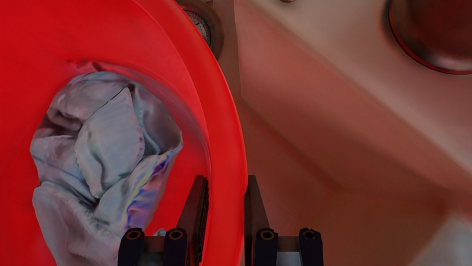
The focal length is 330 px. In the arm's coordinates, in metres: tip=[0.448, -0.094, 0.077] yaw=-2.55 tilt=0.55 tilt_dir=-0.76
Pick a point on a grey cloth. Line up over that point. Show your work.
Grey cloth: at (82, 137)
Where the gripper would land: (248, 188)
Gap right in the picture ~ -0.157 m
Gap up in the picture ~ 0.049 m
Picture right, in the arm's axes = (cos(yaw), sin(yaw)) = (cos(-2.55), sin(-2.55)) = (-0.830, -0.558)
Picture up, in the arm's axes = (-sin(yaw), cos(yaw)) = (0.558, -0.830)
Move = gap right * picture right + gap up * picture up = -0.157 * (-0.830, -0.558) + 0.049 * (0.558, -0.830) = (0.158, 0.047) m
Goal = tip + move = (0.448, -0.094) + (0.158, 0.047) = (0.606, -0.047) m
Distance to move = sqrt(0.158**2 + 0.047**2) = 0.165 m
Lined up before the move (within 0.02 m)? 0.165 >= 0.02, so no
